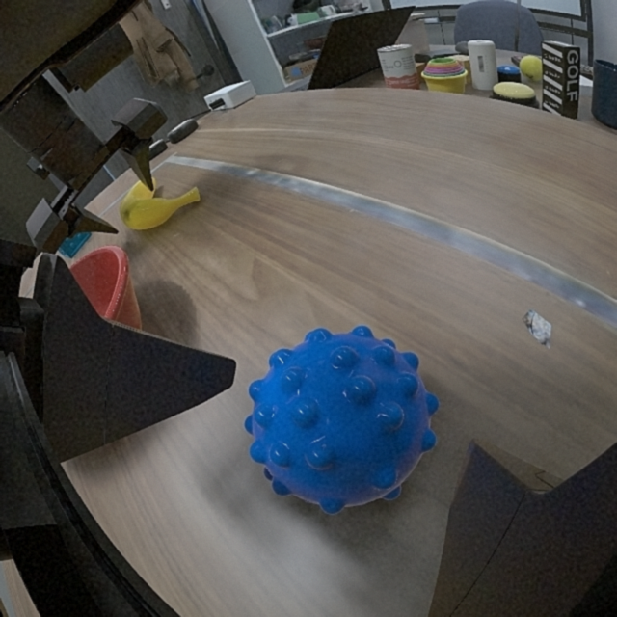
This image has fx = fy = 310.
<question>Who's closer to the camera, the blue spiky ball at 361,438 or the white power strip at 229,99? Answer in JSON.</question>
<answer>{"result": "blue spiky ball"}</answer>
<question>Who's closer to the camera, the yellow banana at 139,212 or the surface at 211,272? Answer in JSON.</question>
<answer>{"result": "surface at 211,272"}</answer>
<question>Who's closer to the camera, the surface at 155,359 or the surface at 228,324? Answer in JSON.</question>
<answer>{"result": "surface at 155,359"}</answer>
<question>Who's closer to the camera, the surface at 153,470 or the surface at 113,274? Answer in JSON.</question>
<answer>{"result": "surface at 153,470"}</answer>
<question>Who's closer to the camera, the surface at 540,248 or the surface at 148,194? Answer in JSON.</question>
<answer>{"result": "surface at 540,248"}</answer>
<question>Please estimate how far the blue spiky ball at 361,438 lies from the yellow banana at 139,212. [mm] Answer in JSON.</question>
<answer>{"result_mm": 325}</answer>
